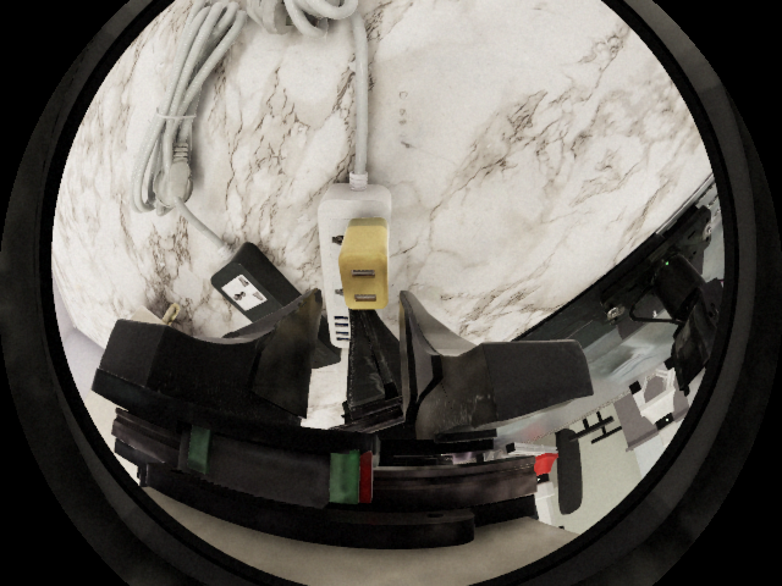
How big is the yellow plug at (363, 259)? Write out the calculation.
Actual span ≈ 5.7 cm
Endpoints: (363, 217), (363, 308)
Span in the image = 308 - 217 = 91 px
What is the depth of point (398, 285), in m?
0.253
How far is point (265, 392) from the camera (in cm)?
7.6
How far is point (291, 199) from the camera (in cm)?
19.3
